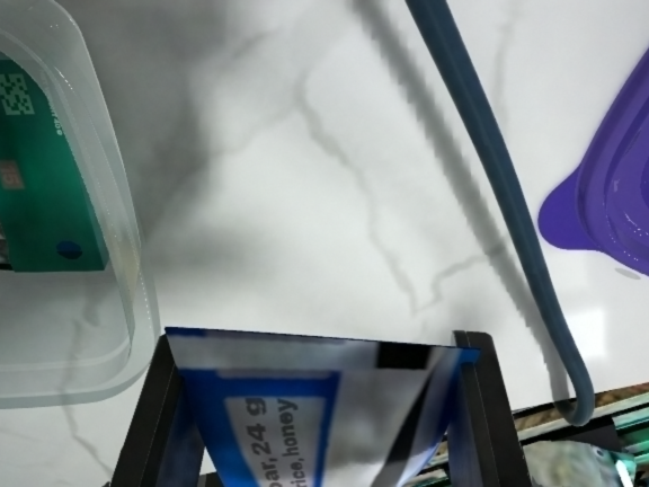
true distance the power cable at (428,19) to the spot at (370,249): 15 centimeters
how much farther the spot at (370,249) is than the power cable at (428,19): 14 centimeters
further back: the spot at (474,242) or the spot at (12,109): The spot at (474,242)
more remote of the spot at (174,131) and the spot at (464,256): The spot at (464,256)
the spot at (310,122) depth from viewpoint: 25 centimeters
distance from camera to the spot at (195,337): 9 centimeters
Distance (the spot at (174,131), the spot at (195,337)): 17 centimeters
